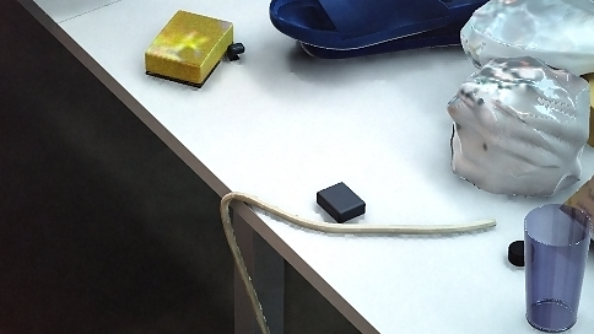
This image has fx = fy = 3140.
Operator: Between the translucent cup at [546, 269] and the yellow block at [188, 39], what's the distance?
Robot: approx 0.63 metres
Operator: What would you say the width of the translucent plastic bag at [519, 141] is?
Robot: About 0.15 metres, judging by the image.
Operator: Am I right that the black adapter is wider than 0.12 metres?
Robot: no
